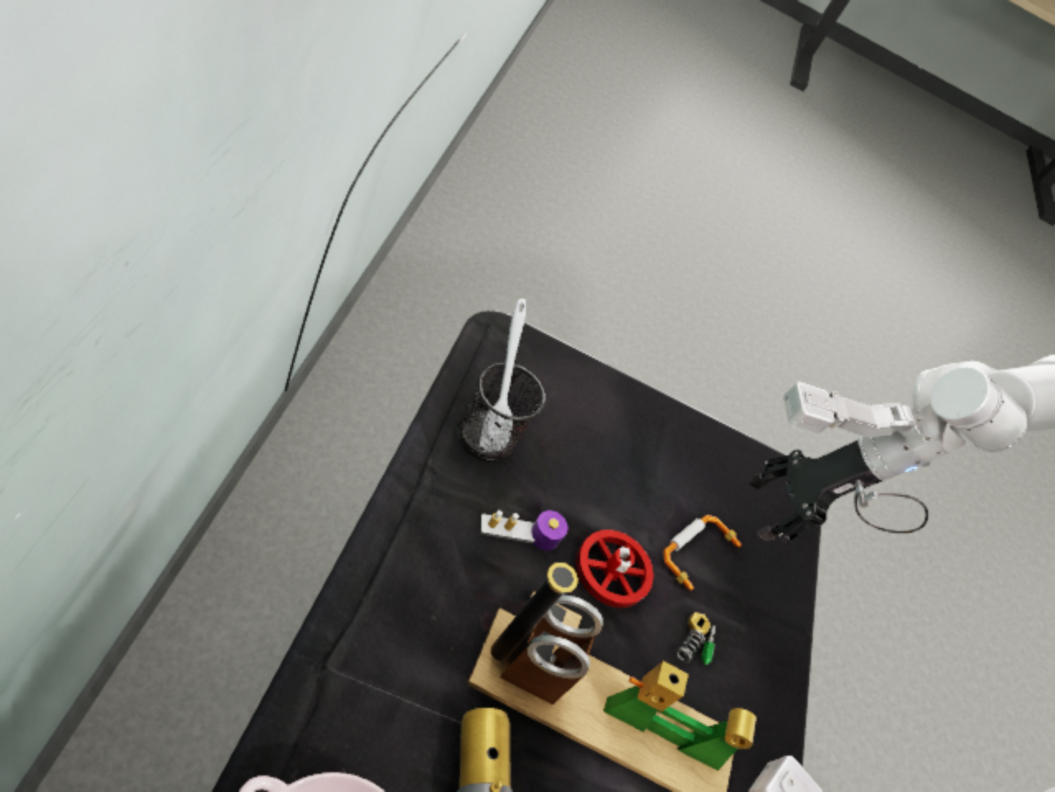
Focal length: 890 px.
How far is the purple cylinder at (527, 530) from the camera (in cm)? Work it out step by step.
True size ≈ 10.7 cm
Edge pixels: (480, 530), (566, 530)
Size in pixels = 566 - 480 = 86 px
Depth = focal length · true size / size in pixels = 890 · 10.7 / 86 = 110.7 cm
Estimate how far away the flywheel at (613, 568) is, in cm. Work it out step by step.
True size ≈ 9.9 cm
Edge pixels: (585, 540), (642, 597)
Size in pixels = √((642 - 585)² + (597 - 540)²) = 81 px
Depth = focal length · true size / size in pixels = 890 · 9.9 / 81 = 108.8 cm
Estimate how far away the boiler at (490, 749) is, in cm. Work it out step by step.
True size ≈ 4.9 cm
Edge pixels: (460, 749), (509, 749)
Size in pixels = 509 - 460 = 49 px
Depth = focal length · true size / size in pixels = 890 · 4.9 / 49 = 89.0 cm
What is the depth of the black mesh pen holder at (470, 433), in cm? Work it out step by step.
True size ≈ 7.8 cm
Edge pixels: (471, 398), (527, 426)
Size in pixels = √((527 - 471)² + (426 - 398)²) = 63 px
Depth = focal length · true size / size in pixels = 890 · 7.8 / 63 = 110.2 cm
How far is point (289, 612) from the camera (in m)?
1.704
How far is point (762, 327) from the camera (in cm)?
279.1
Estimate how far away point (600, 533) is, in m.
1.125
